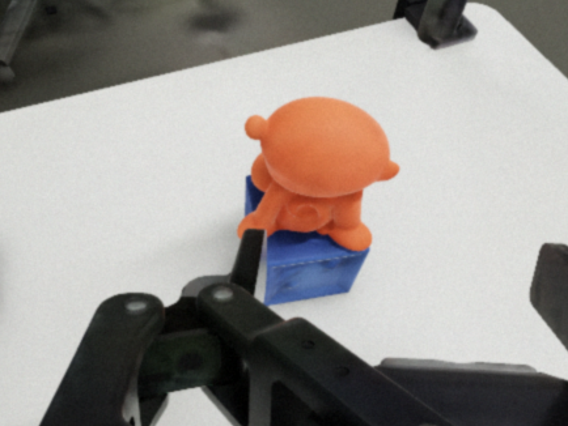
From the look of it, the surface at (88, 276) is 27.9cm from the camera.
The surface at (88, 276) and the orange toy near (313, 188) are 15.7cm apart.
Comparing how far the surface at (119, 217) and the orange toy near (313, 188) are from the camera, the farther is the surface at (119, 217).
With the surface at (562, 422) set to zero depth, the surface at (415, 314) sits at 19.9cm.
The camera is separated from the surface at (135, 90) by 35.9cm.
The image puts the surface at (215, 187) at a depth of 31.9cm.
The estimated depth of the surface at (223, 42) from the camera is 151.1cm.
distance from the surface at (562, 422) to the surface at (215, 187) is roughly 25.8cm
